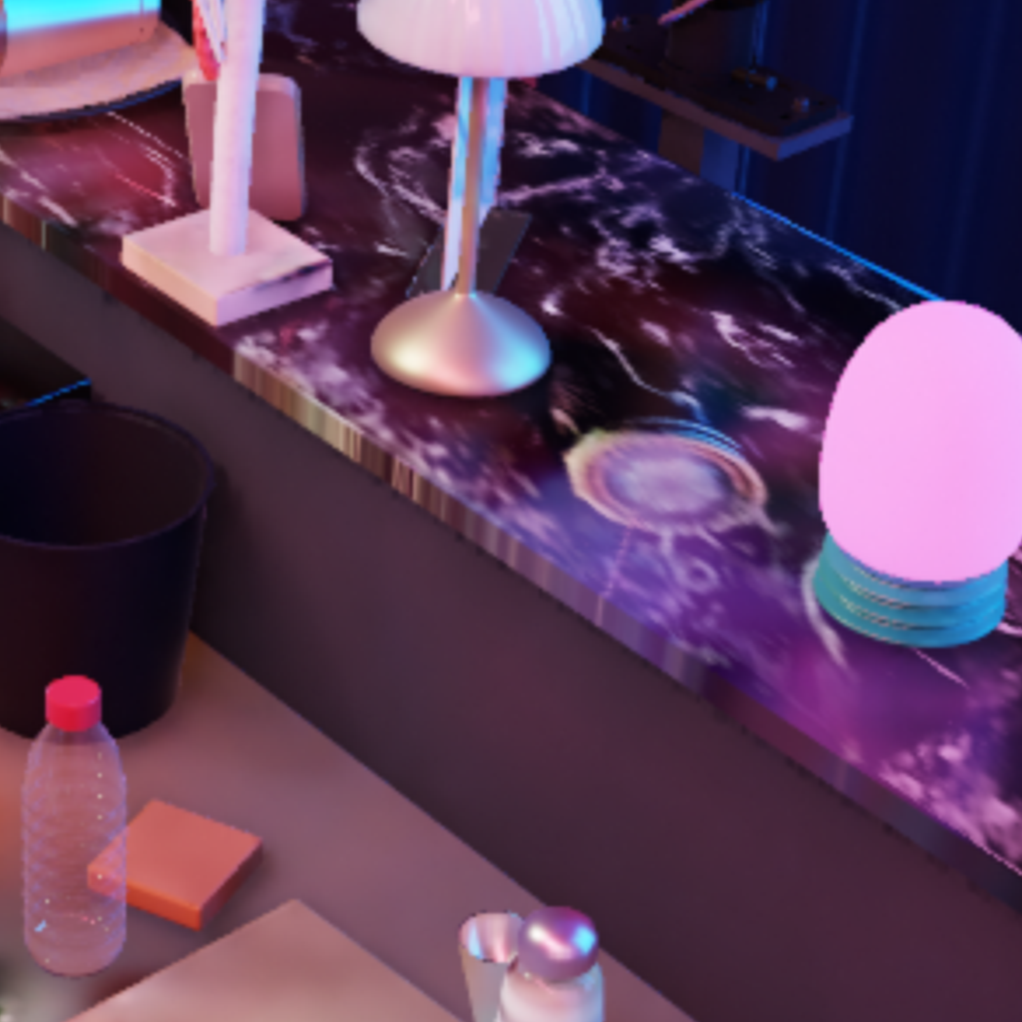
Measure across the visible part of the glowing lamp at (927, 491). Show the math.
Real span ≈ 19.0 cm
Opposite edges: (902, 643), (958, 305)
Span in pixels = √((958 − 902)² + (643 − 305)²) = 343 px
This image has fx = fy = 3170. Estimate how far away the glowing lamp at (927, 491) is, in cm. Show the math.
Distance = focal length × real span ÷ span in pixels = 3170 × 19.0 ÷ 343 = 175.6 cm
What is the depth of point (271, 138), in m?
2.03
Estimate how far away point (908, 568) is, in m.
1.70
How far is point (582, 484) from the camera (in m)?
1.86
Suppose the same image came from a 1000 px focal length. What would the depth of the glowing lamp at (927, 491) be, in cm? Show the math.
Distance = focal length × real span ÷ span in pixels = 1000 × 19.0 ÷ 343 = 55.4 cm
